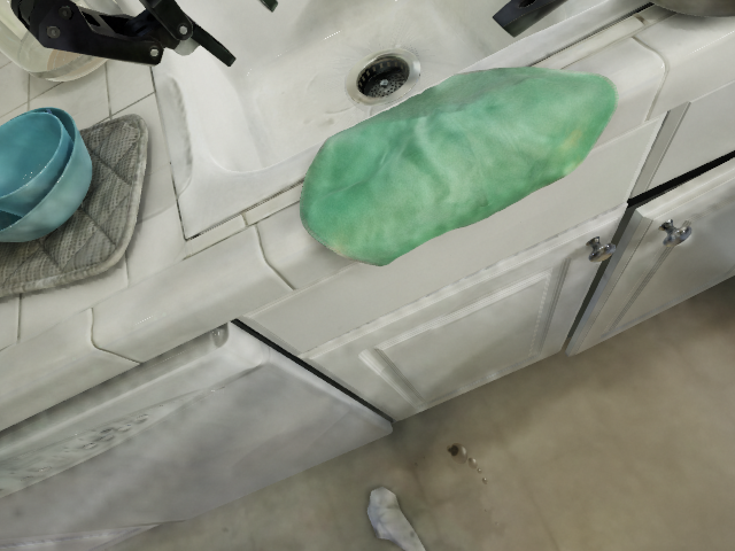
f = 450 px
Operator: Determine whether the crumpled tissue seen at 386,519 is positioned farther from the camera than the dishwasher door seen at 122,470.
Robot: Yes
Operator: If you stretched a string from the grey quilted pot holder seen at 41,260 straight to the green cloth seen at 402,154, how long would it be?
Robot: Straight line: 331 millimeters.
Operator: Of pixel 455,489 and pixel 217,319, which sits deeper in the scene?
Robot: I think pixel 455,489.
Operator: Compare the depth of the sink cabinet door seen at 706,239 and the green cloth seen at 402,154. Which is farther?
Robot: The sink cabinet door is deeper.
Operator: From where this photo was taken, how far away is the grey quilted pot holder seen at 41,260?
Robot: 385 millimeters or so.
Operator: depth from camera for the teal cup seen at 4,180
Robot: 410 millimeters from the camera.
